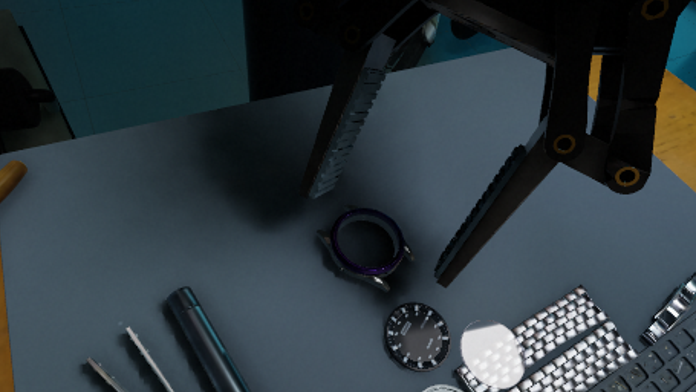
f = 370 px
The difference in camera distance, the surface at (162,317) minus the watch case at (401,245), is -1.2 inches.
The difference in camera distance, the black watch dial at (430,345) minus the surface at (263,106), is -3.0 inches.
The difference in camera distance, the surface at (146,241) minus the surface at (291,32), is -10.9 inches.
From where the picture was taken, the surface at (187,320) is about 5.9 inches away.
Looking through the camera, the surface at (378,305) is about 7.0 inches away.
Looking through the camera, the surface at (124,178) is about 7.7 inches away.
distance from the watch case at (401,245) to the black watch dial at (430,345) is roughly 1.9 inches
